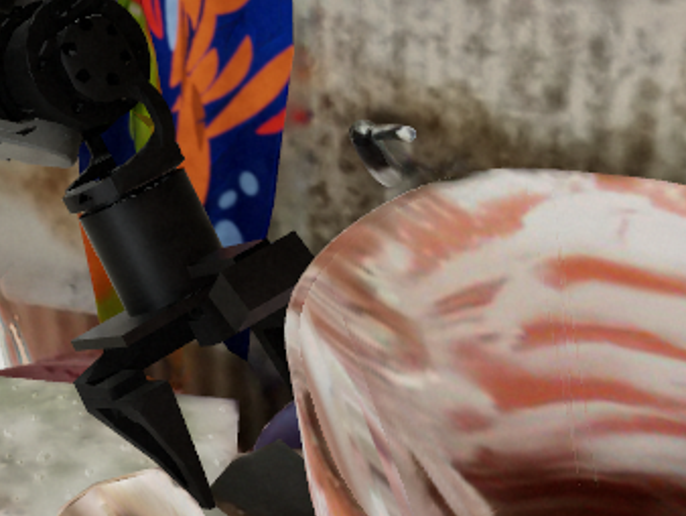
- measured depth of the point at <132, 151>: 124.4 cm
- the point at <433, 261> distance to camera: 66.1 cm
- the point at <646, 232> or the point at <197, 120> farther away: the point at <197, 120>
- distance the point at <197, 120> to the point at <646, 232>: 62.3 cm
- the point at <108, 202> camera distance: 72.1 cm
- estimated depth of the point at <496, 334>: 68.8 cm
